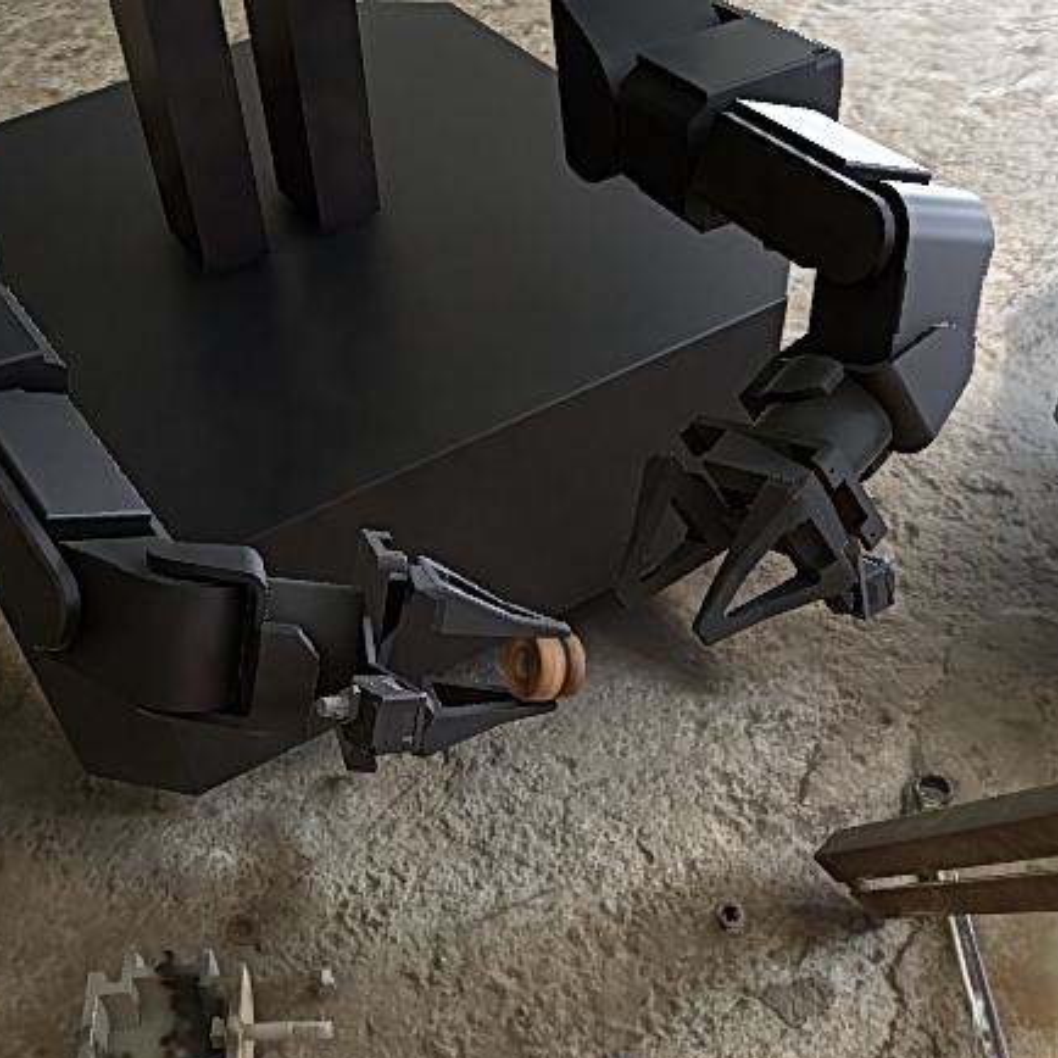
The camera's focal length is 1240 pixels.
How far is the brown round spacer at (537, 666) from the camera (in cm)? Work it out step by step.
True size ≈ 3.9 cm
Edge pixels: (505, 666), (584, 666)
Apparent size = 584 - 505 = 79 px
Depth = focal length × true size / apparent size = 1240 × 3.9 / 79 = 61.2 cm
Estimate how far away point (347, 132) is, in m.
0.888
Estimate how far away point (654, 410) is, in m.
0.833
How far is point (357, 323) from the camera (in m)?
0.852
